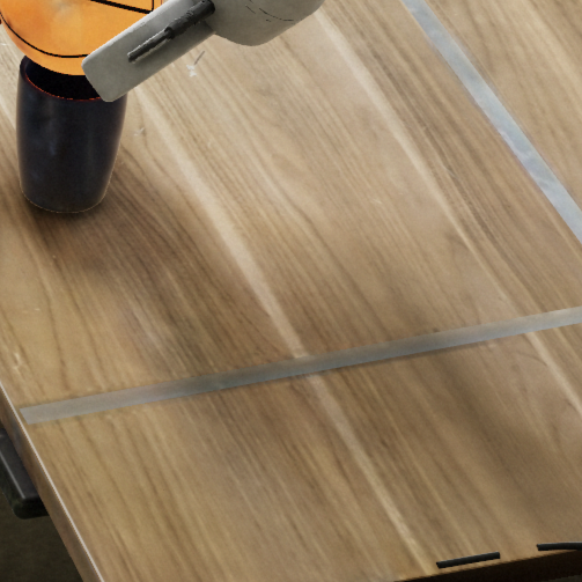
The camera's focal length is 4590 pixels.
Estimate the distance that separates the spot at pixel 267,319 and the spot at pixel 74,468. (in m) Format: JSON
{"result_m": 0.23}
Guess how far the spot at pixel 573,170 is from the lens. (in m) Format: JSON
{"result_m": 3.47}
Camera-to-spot at pixel 75,56 range? (in m) Format: JSON
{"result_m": 3.23}
